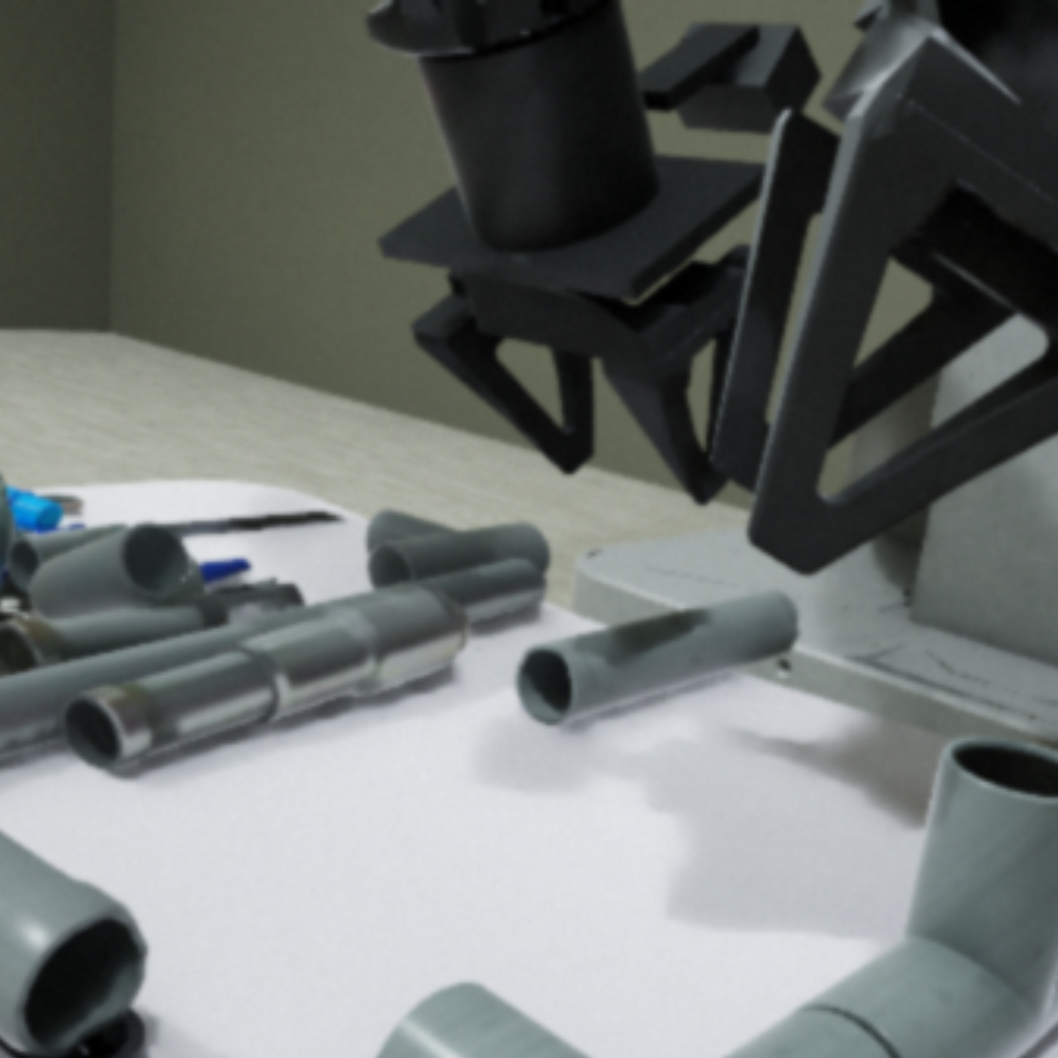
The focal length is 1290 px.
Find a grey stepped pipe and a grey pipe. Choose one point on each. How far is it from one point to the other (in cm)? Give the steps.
Grey stepped pipe: at (431, 626), depth ≈ 43.5 cm
Grey pipe: at (588, 660), depth ≈ 42.6 cm
Offset in the image plane ≈ 5.4 cm
Depth offset = 43.5 - 42.6 = 0.9 cm
Distance = sqrt(offset in the image plane^2 + depth offset^2) = sqrt(5.4^2 + 0.9^2) = 5.5 cm
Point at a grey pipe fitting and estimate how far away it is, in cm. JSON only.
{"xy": [987, 984], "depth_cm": 24.8}
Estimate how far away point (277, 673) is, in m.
0.387
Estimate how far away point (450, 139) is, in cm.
34.8
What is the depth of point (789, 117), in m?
0.271
